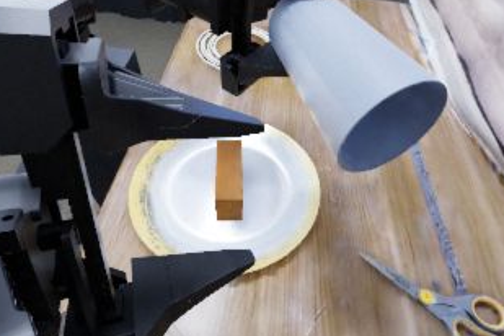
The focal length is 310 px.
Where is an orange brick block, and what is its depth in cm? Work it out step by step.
Position in the image: (232, 175)
Edges: (229, 140), (229, 221)
Size in pixels = 221 - 140 = 81 px
Physical size ≈ 11.0 cm
Depth = focal length × physical size / size in pixels = 310 × 11.0 / 81 = 42.1 cm
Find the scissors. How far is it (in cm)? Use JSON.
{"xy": [449, 309], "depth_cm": 38.3}
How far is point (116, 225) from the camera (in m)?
0.395
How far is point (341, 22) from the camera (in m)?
0.238
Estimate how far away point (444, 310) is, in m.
0.381
